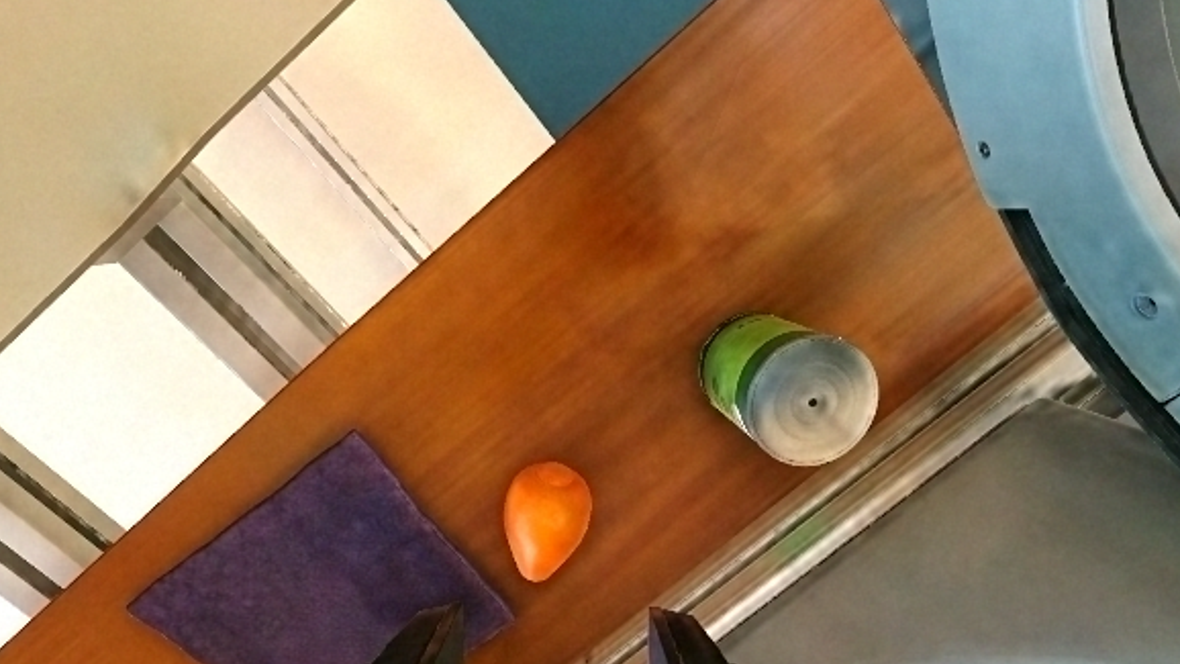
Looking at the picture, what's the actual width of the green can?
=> About 1.7 in
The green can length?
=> About 2.7 in
